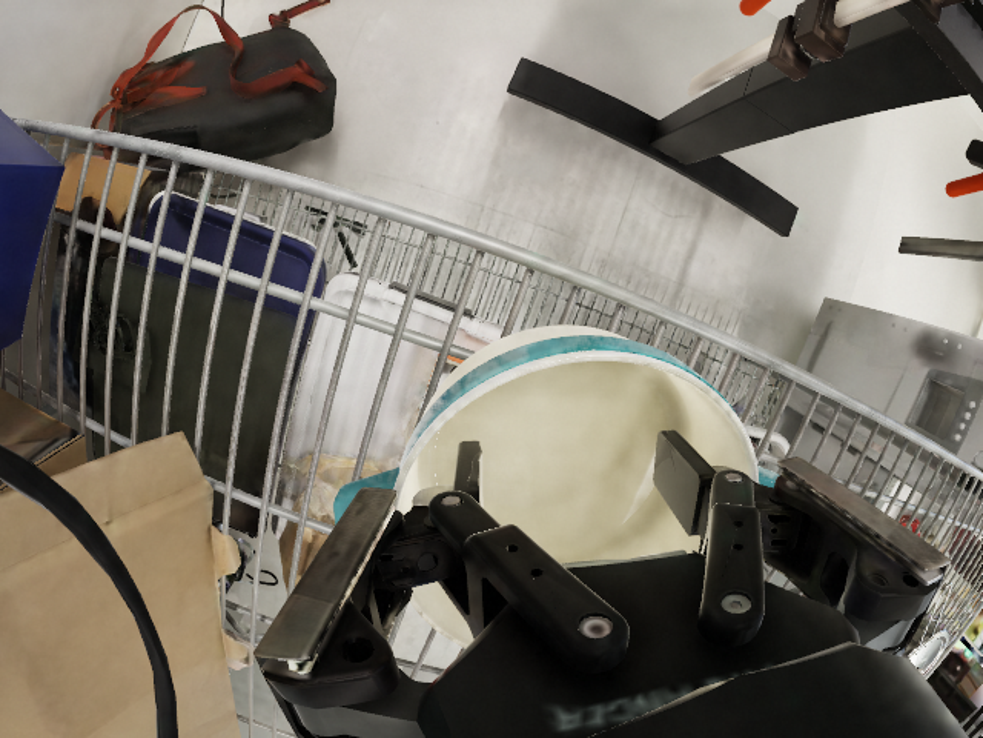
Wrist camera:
Measured sideways from the fingers, the position of the point at (765,40) is 14.6 centimetres to the right.
Measured sideways from the fingers, the position of the point at (794,62) is 14.2 centimetres to the right.
Measured sideways from the fingers, the position of the point at (522,263) is 1.5 centimetres to the left.
